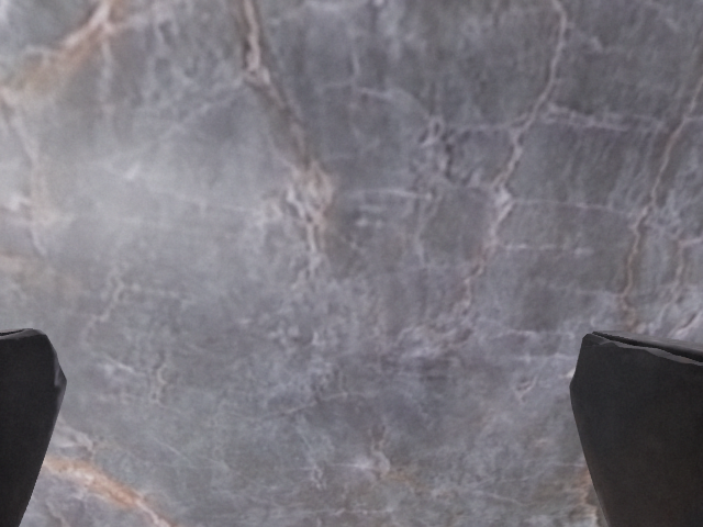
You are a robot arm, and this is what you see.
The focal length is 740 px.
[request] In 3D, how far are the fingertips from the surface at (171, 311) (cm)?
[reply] Distance is 8.6cm.
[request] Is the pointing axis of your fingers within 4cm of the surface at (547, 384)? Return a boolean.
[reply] false
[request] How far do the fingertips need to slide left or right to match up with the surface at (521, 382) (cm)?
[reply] Roughly 4.8cm right for the surface at (521, 382).
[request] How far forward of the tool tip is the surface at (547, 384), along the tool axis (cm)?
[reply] Approx. 5.3cm.
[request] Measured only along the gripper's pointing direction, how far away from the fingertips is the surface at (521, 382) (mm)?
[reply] 53mm.
